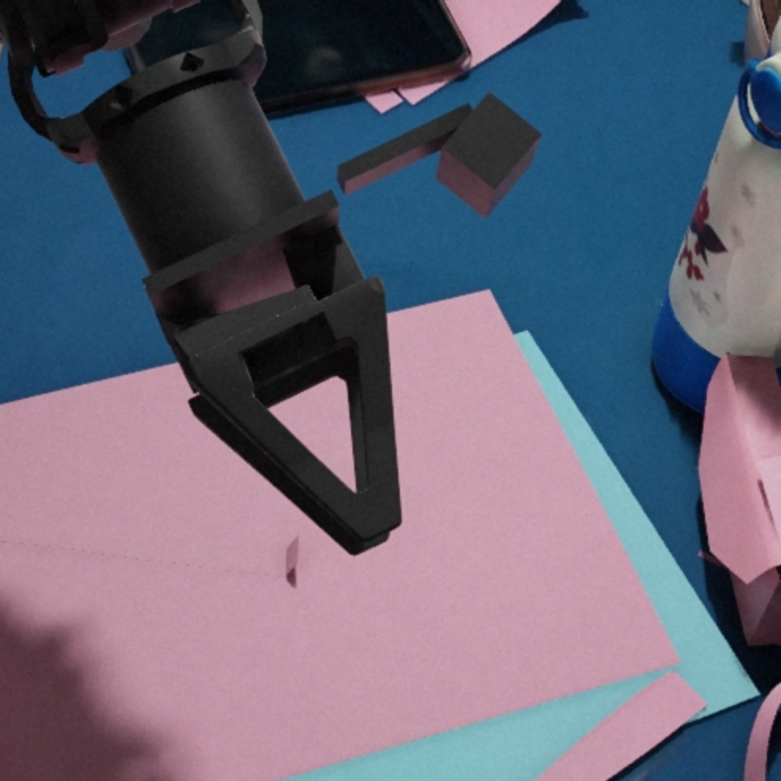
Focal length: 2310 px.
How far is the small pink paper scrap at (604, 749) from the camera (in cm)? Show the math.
Actual span ≈ 2.0 cm
Edge pixels: (590, 730), (620, 769)
Apparent span = √((620 - 590)² + (769 - 730)²) = 49 px
Depth = focal length · actual span / apparent span = 2310 · 2.0 / 49 = 94.3 cm
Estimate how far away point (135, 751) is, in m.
0.941
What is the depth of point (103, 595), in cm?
98.1
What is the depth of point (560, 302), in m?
1.100
